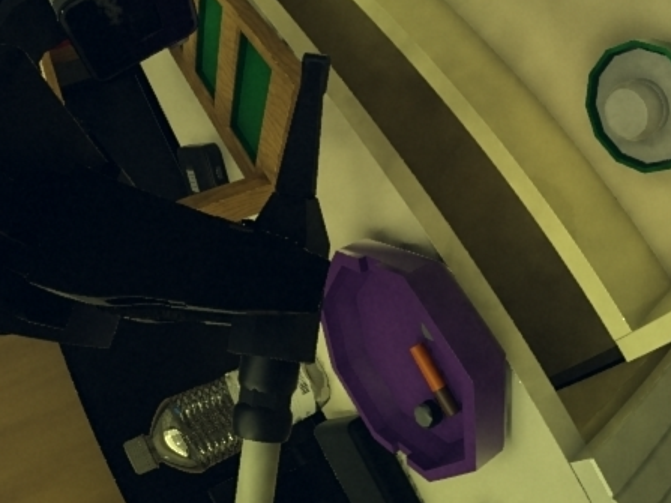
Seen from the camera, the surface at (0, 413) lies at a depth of 44 cm.
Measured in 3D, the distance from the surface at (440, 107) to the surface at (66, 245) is 38 cm.
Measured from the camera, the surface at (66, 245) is 9 cm away.
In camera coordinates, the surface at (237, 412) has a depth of 11 cm.
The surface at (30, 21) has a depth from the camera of 13 cm.
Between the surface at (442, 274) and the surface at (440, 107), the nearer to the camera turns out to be the surface at (442, 274).
